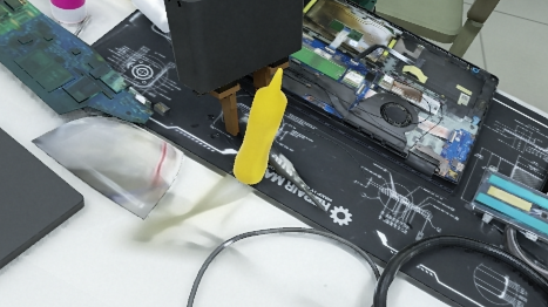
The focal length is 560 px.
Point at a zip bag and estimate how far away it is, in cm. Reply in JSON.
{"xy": [136, 188], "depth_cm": 55.8}
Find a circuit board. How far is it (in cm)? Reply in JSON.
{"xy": [39, 45], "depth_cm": 60.4}
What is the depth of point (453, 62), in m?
0.77
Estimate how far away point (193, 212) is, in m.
0.57
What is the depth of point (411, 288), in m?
0.57
